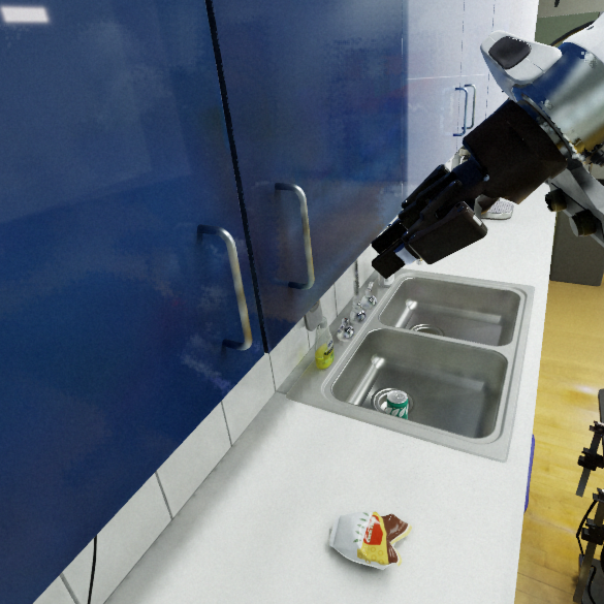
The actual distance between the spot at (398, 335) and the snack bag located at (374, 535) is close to 71 cm.
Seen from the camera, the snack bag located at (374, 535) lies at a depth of 84 cm.
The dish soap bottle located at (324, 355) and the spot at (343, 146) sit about 84 cm from each other.
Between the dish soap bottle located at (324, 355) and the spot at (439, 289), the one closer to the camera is the dish soap bottle located at (324, 355).
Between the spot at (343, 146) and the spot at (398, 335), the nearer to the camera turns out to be the spot at (343, 146).
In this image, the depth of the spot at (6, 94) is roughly 20 cm.
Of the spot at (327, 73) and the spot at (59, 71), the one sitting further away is the spot at (327, 73).
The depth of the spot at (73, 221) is 24 cm.
